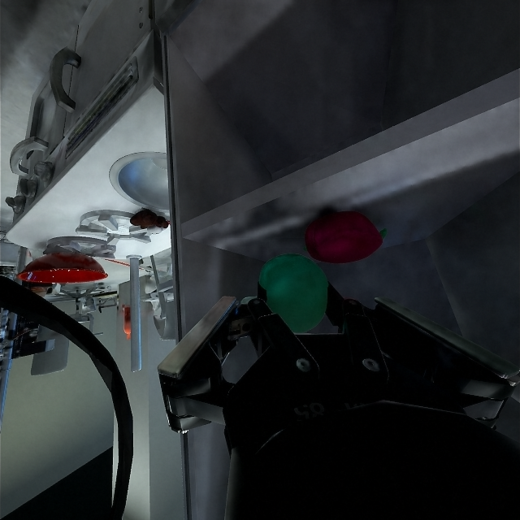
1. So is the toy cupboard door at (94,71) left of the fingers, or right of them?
left
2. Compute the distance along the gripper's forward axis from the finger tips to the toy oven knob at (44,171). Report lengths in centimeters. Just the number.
17.4
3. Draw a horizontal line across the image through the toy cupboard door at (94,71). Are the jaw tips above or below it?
below
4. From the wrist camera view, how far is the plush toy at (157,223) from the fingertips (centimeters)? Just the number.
33.4
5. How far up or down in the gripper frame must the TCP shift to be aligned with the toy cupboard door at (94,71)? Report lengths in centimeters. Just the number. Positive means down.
-26.8
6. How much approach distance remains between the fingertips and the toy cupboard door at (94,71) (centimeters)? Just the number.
18.9
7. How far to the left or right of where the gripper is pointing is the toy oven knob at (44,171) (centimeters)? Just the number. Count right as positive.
-38.6
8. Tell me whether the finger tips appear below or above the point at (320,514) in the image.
above
